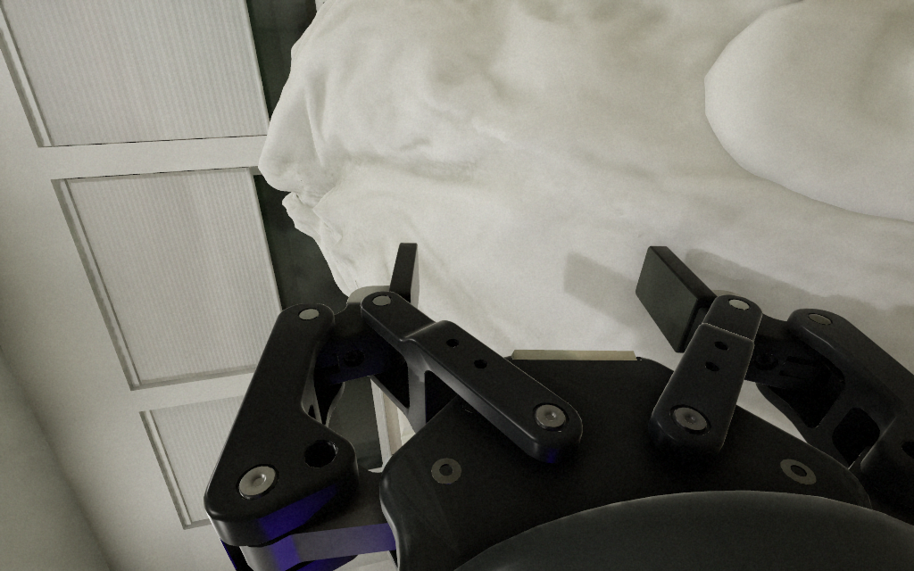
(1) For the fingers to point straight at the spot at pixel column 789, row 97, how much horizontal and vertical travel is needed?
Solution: right by 9.0 cm and up by 5.8 cm
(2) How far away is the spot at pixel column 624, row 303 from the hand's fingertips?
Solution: around 5.9 cm
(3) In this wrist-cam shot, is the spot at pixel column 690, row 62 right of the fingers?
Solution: yes
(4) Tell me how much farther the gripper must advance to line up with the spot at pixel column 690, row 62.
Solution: around 4.7 cm
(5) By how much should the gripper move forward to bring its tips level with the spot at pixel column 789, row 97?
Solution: around 0.7 cm
